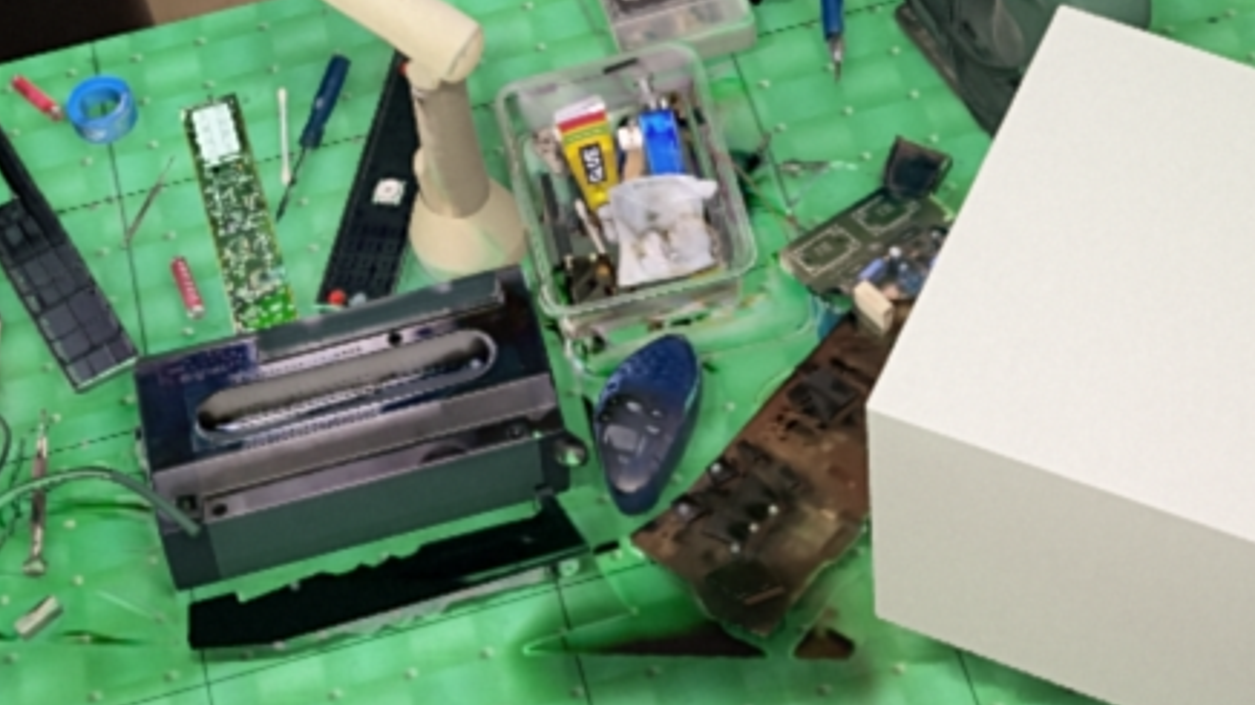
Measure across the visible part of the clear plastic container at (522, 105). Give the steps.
True size ≈ 12.4 cm
Opposite edges: (518, 217), (730, 164)
Size in pixels = √((730 - 518)² + (217 - 164)²) = 219 px
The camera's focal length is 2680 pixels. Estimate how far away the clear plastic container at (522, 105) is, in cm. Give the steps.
Depth = focal length × true size / size in pixels = 2680 × 12.4 / 219 = 151.7 cm
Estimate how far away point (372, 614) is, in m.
1.38
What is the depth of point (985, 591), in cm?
125.3
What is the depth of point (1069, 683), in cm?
128.9
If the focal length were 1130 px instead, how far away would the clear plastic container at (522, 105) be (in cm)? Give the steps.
Depth = focal length × true size / size in pixels = 1130 × 12.4 / 219 = 64.0 cm
